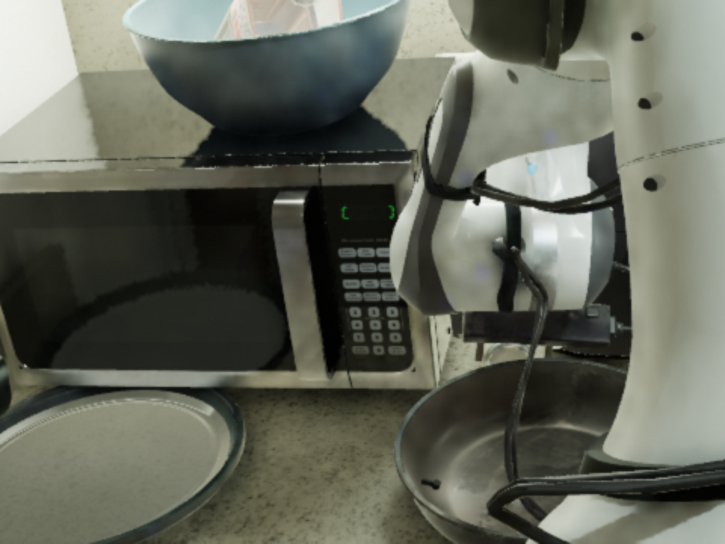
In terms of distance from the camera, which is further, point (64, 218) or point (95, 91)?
point (95, 91)

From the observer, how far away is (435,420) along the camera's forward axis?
3.645 feet

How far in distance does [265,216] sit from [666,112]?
2.254 feet

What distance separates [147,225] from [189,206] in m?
0.053

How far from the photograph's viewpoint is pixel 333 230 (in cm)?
110.9

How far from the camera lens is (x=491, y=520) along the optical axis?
1021 mm

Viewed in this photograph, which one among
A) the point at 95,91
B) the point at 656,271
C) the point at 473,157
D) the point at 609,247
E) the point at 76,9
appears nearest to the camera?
the point at 656,271

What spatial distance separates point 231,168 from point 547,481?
71.5cm

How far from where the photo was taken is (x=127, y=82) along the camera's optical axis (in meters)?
1.387

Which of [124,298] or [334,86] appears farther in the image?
[124,298]

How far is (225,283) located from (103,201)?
0.474ft

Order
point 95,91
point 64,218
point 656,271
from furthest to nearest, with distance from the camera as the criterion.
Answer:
point 95,91
point 64,218
point 656,271

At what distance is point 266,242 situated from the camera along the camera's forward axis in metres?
1.130

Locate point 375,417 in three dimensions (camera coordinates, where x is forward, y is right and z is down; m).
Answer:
(1.194, 0.013, 0.152)

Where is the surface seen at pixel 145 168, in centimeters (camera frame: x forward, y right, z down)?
(112.7, -21.1, -10.1)

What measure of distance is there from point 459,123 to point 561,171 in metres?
0.171

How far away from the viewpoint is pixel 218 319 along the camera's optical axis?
1185 mm

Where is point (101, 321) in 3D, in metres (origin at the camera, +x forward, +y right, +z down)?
(1.215, -0.274, 0.052)

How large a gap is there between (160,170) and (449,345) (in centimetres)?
39.1

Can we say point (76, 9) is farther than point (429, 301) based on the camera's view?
Yes

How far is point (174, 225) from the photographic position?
3.745 ft

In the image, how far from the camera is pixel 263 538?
104.6 cm

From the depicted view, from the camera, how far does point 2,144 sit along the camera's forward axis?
4.062ft
